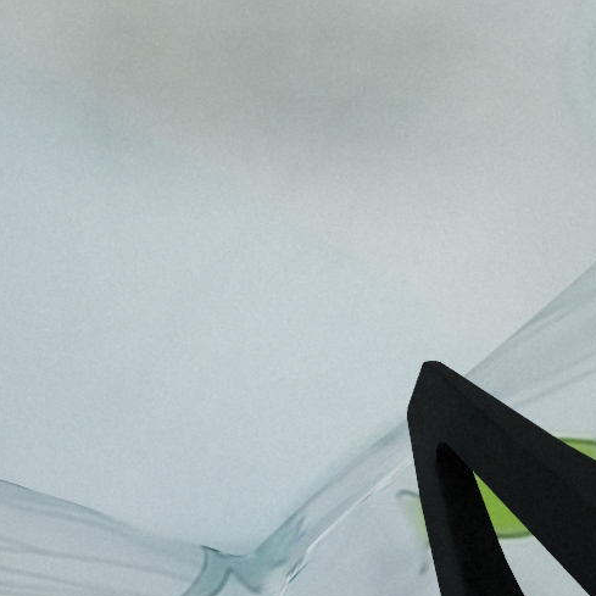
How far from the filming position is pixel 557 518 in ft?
0.265

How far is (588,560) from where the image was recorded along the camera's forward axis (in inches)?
2.97

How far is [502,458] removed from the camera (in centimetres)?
9.2

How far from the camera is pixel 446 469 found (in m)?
0.112

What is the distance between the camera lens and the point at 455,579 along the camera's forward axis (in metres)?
0.105

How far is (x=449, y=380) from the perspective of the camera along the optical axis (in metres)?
0.110

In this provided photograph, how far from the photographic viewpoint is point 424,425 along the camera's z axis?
0.118 m

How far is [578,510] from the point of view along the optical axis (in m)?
0.077
